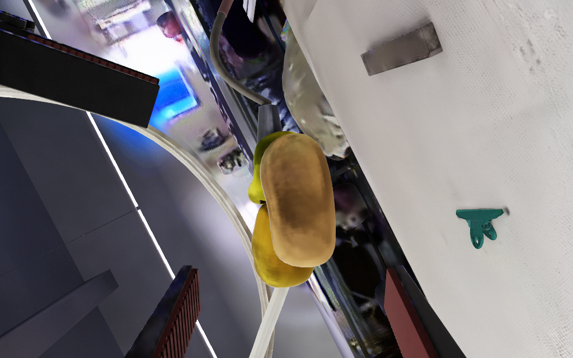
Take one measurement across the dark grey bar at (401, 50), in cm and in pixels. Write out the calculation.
Physical span ≈ 4.7 cm
Edges: (396, 38), (407, 64)
Apparent span = √((407 - 396)² + (64 - 38)²) = 28 px
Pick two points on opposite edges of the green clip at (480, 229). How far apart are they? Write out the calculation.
Physical span ≈ 6.8 cm
Edges: (480, 209), (480, 248)
Apparent span = 248 - 209 = 39 px
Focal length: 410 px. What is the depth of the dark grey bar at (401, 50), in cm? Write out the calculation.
Distance = focal length × physical span / apparent span = 410 × 4.7 / 28 = 68.8 cm
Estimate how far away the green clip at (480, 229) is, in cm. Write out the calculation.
Distance = focal length × physical span / apparent span = 410 × 6.8 / 39 = 71.5 cm
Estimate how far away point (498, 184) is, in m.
0.650
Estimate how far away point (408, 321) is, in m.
0.155
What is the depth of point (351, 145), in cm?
121.7
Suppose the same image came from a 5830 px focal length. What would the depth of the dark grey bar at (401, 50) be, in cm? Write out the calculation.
Distance = focal length × physical span / apparent span = 5830 × 4.7 / 28 = 978.6 cm
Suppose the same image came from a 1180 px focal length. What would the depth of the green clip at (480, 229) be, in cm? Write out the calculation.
Distance = focal length × physical span / apparent span = 1180 × 6.8 / 39 = 205.7 cm
